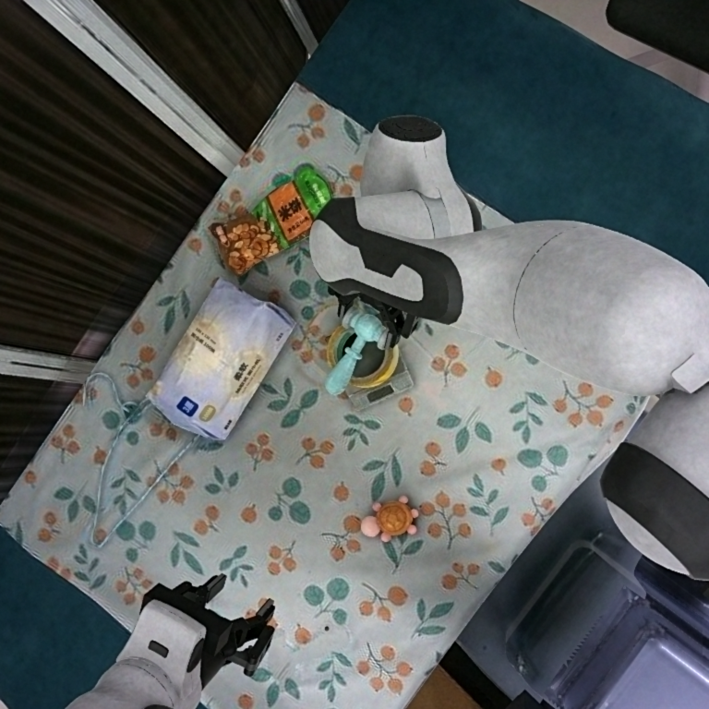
| the toy turtle at <400, 516> z-depth | 104.2 cm |
| the silver scale at <395, 387> camera range | 107.7 cm |
| Distance (the silver scale at <395, 387>, the toy turtle at <400, 516>) | 19.0 cm |
| Distance (the light blue toy hammer at <371, 327>, the spot at <174, 574>) | 51.7 cm |
| depth reading for the light blue toy hammer at <371, 327> | 100.3 cm |
